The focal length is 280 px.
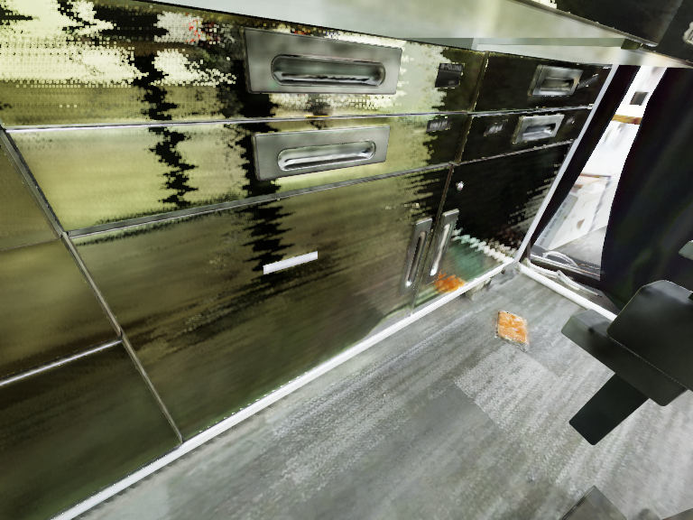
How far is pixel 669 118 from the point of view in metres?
0.901

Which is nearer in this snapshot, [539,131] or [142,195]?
[142,195]

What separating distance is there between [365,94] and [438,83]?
0.141 m

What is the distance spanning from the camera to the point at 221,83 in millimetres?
270

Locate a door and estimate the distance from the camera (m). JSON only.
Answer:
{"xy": [486, 210], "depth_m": 0.744}

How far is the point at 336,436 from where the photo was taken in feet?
2.318

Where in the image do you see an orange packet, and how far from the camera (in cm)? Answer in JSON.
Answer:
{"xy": [508, 323], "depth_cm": 104.3}

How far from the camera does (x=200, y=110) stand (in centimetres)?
27.1

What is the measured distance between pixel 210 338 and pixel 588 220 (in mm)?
1999

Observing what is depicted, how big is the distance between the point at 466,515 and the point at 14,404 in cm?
77.8

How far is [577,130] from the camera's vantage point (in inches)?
31.55

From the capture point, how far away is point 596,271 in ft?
4.307

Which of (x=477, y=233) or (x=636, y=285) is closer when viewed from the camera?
(x=477, y=233)

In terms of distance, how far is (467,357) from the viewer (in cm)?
92.9

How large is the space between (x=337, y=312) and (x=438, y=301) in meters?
0.409

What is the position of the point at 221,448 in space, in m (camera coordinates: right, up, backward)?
(-0.294, -0.443, -0.669)

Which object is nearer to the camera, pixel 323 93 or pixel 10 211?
pixel 10 211

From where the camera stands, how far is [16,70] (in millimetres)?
198

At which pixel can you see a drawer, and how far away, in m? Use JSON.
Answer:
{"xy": [93, 172], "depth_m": 0.249}

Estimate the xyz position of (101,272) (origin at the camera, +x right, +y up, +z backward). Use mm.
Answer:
(-254, -13, -295)
